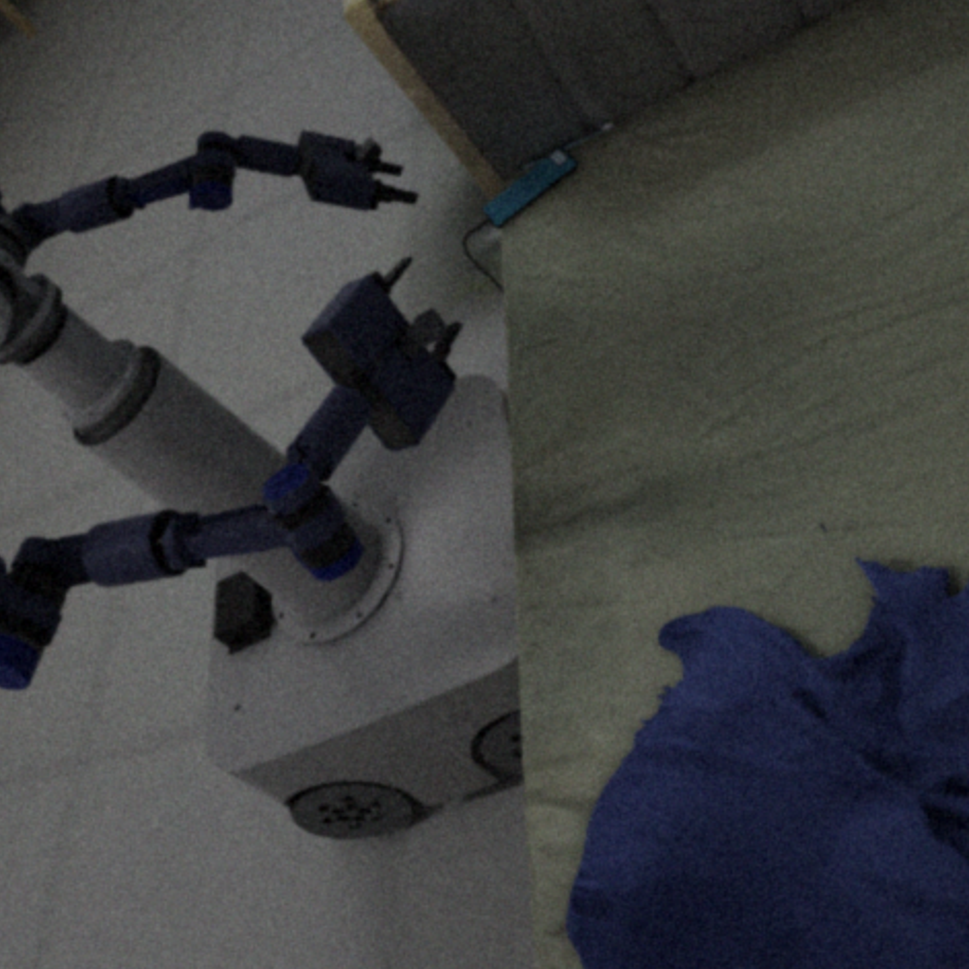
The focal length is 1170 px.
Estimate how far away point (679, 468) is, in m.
1.327
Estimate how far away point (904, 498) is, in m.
1.141
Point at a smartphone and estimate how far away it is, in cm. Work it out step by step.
Position in the image: (503, 206)
Opposite edges: (489, 219), (571, 154)
Size in pixels = √((571 − 489)² + (219 − 154)²) = 105 px
Physical size ≈ 15.7 cm
Depth = focal length × physical size / size in pixels = 1170 × 15.7 / 105 = 174.9 cm
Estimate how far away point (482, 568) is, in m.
1.660
